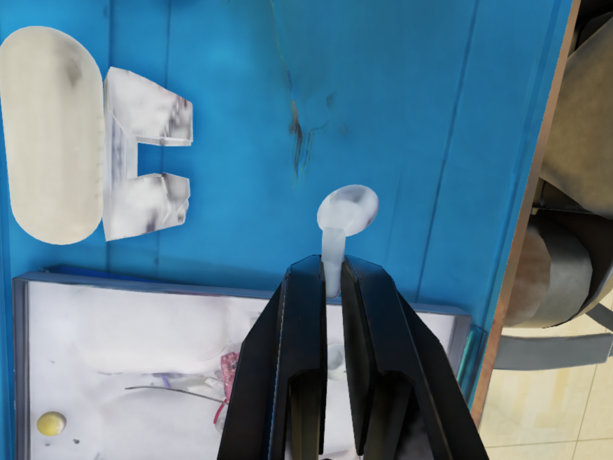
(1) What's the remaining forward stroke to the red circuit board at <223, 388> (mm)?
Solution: Estimated 12 mm.
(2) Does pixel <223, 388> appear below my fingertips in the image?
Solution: Yes.
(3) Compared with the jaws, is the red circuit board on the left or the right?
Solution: Left, I think.
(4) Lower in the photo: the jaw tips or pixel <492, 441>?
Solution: In the photo, pixel <492, 441> appears lower than the jaw tips.
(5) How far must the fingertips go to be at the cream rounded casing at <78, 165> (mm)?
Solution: About 75 mm straight-line.
